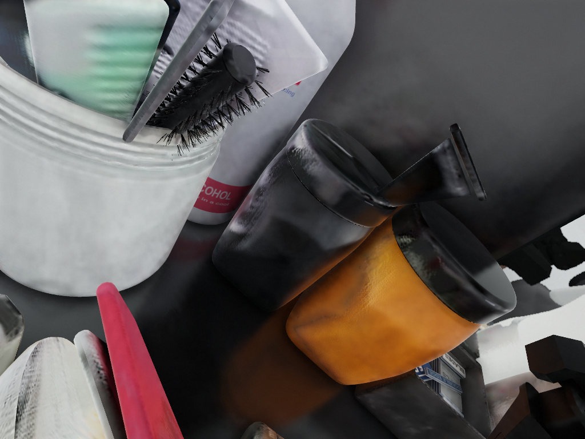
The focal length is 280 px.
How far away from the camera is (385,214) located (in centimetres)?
18.9

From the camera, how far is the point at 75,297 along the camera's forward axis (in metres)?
0.18

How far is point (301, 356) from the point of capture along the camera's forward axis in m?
0.25

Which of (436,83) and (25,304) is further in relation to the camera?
(436,83)

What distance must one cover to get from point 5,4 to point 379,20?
232mm

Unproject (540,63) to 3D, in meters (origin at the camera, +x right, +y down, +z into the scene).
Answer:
(0.172, -0.108, 0.196)

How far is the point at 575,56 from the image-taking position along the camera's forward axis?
18.8 cm

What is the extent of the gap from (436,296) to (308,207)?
3.71 inches

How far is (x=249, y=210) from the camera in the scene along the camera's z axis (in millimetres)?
202

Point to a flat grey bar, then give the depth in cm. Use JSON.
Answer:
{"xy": [163, 85], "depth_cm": 8.3}

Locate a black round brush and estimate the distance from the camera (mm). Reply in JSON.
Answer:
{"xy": [207, 84], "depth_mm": 92}

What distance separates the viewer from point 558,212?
22.0 cm

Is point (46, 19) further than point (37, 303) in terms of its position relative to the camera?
No

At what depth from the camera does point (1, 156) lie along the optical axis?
0.11 metres

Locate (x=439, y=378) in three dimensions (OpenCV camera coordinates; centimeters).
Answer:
(13.3, 14.5, 25.7)

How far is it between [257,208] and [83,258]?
0.10 m

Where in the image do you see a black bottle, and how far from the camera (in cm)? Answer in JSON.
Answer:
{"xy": [292, 224], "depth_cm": 18.6}

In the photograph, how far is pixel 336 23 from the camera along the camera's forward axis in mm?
178

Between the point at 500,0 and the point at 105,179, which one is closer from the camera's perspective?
the point at 105,179

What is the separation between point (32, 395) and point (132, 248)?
11.2cm
